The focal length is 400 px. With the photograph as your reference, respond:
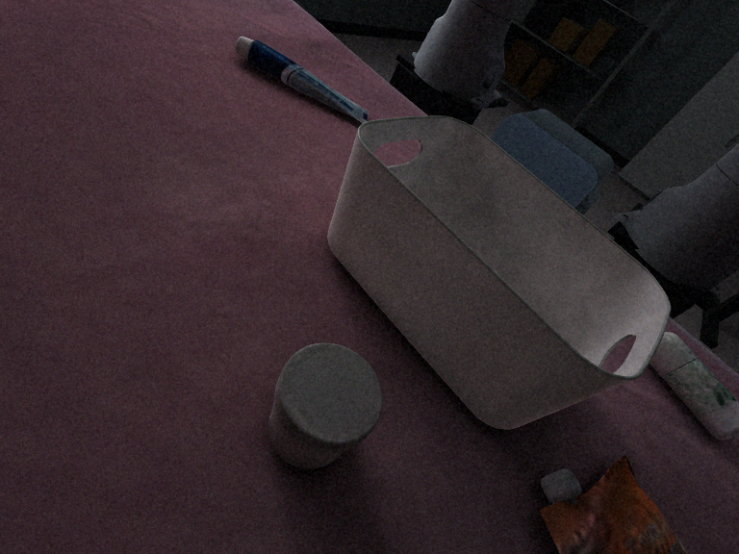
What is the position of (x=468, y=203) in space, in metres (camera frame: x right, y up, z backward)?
(0.098, 0.073, -0.402)

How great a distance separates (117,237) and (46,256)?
4.1cm

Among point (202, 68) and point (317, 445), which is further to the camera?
point (202, 68)

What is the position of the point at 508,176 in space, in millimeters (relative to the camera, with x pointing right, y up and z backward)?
(127, 92, -369)

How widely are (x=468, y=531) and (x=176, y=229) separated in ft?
0.92

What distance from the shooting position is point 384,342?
30.7 cm

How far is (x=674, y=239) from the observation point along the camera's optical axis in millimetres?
578

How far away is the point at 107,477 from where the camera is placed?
0.19 m

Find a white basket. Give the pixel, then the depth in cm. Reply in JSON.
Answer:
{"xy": [502, 234], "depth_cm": 38.8}

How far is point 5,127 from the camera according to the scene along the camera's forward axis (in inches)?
11.74

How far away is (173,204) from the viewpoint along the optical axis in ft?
1.03

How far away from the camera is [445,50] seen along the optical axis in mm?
711

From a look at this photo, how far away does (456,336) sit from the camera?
0.27 metres

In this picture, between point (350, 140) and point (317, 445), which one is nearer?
point (317, 445)

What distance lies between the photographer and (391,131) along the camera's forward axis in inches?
12.74

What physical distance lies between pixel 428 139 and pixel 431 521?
11.90 inches

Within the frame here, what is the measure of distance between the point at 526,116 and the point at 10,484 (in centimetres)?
83.8

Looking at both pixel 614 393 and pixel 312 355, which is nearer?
pixel 312 355
